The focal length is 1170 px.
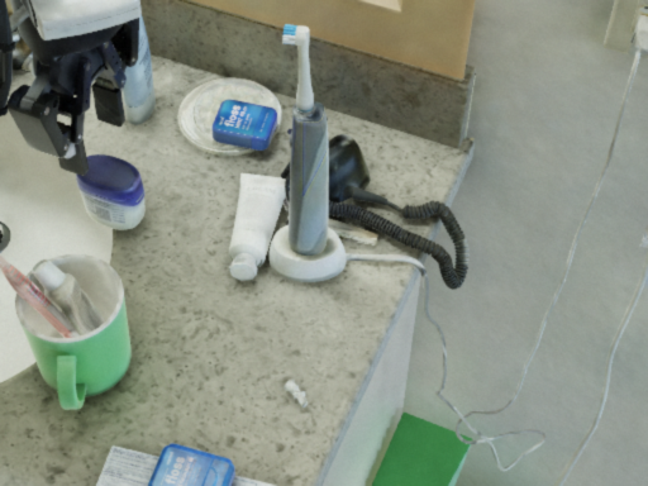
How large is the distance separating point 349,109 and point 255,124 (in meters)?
0.09

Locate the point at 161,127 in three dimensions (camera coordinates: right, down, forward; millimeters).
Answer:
(-146, -104, 1051)

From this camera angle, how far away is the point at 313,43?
1013 mm

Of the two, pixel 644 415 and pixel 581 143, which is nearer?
pixel 581 143

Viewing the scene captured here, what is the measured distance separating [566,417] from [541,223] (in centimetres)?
31.8

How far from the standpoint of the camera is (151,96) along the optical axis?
3.440 feet

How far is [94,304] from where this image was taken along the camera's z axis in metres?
0.89

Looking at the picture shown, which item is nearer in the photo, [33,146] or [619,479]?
[33,146]

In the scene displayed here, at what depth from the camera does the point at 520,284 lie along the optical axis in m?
1.18

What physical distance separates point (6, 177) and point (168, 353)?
0.37m

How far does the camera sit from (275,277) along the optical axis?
949 millimetres

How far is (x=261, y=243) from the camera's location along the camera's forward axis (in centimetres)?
93.8

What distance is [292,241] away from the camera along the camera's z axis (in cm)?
92.5

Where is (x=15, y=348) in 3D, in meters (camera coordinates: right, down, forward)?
(-0.277, 0.095, 1.052)

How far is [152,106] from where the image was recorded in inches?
41.65

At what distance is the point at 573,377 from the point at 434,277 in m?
0.19

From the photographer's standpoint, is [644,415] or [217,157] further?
[644,415]

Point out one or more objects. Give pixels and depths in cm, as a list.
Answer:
- blue floss container [255,133]: 101.4 cm
- white round charger [306,267]: 93.3 cm
- electric toothbrush [306,210]: 89.0 cm
- white tube [257,233]: 94.1 cm
- purple capped small container [110,175]: 94.0 cm
